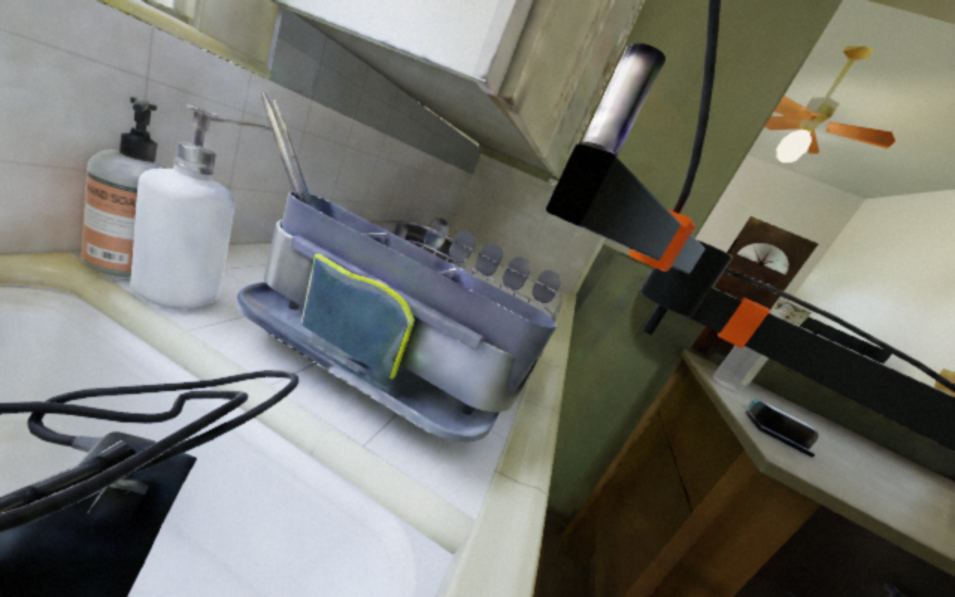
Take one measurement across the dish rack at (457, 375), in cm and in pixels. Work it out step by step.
True size ≈ 29.3 cm
Opposite edges: (271, 242), (531, 371)
Size in the image = sqrt((531 - 271)^2 + (371 - 242)^2) = 290 px
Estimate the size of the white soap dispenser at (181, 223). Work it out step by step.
True size ≈ 14.2 cm
Opposite edges: (167, 308), (190, 171)
Size in the image = sqrt((190 - 167)^2 + (308 - 171)^2) = 139 px
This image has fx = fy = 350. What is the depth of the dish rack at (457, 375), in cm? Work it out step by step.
Depth = focal length * true size / size in the image = 350 * 29.3 / 290 = 35.4 cm
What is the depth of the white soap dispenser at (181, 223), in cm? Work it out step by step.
Depth = focal length * true size / size in the image = 350 * 14.2 / 139 = 35.8 cm
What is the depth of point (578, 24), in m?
0.599
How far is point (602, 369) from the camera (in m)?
1.350
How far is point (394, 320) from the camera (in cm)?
32.1
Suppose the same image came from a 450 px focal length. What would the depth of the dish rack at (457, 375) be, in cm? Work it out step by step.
Depth = focal length * true size / size in the image = 450 * 29.3 / 290 = 45.5 cm
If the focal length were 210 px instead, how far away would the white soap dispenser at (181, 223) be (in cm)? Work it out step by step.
Depth = focal length * true size / size in the image = 210 * 14.2 / 139 = 21.5 cm
